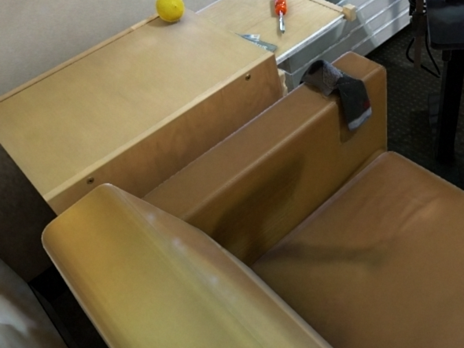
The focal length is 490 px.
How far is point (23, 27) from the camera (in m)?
1.163
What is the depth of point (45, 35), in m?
1.206
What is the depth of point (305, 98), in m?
1.027
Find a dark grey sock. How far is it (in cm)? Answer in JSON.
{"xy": [328, 79], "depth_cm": 100.3}
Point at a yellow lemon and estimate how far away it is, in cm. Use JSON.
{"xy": [170, 12], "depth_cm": 119.4}
